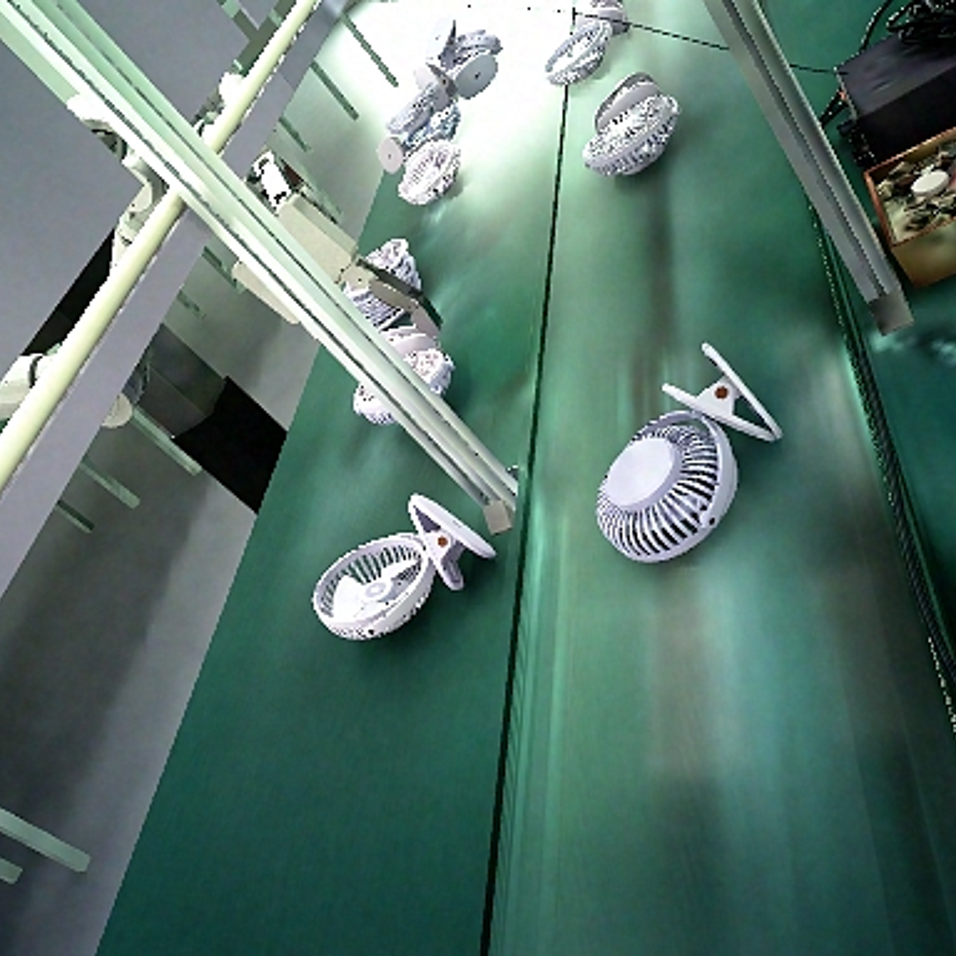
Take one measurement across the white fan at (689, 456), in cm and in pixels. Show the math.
Physical size ≈ 18.8 cm
Opposite edges: (620, 552), (742, 383)
Apparent size = √((742 - 620)² + (552 - 383)²) = 208 px
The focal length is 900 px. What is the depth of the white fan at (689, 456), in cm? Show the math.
Depth = focal length · physical size / apparent size = 900 · 18.8 / 208 = 81.3 cm
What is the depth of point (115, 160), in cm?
74.3
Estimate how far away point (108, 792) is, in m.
2.746
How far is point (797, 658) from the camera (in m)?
0.684
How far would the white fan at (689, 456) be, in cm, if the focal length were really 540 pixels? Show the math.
Depth = focal length · physical size / apparent size = 540 · 18.8 / 208 = 48.8 cm
